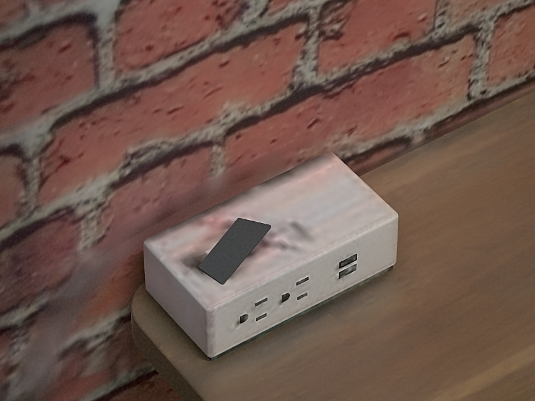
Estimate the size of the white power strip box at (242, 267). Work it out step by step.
Actual size ~ 14.7 cm
Opposite edges: (163, 307), (381, 198)
Size in the image = sqrt((381 - 163)**2 + (307 - 198)**2) = 244 px
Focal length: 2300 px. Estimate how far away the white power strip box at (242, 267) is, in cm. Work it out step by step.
Depth = focal length * actual size / size in the image = 2300 * 14.7 / 244 = 138.6 cm
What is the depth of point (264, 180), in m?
1.436
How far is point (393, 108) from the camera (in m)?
1.465
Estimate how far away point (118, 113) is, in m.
1.308
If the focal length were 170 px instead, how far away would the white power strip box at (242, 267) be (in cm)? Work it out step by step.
Depth = focal length * actual size / size in the image = 170 * 14.7 / 244 = 10.2 cm
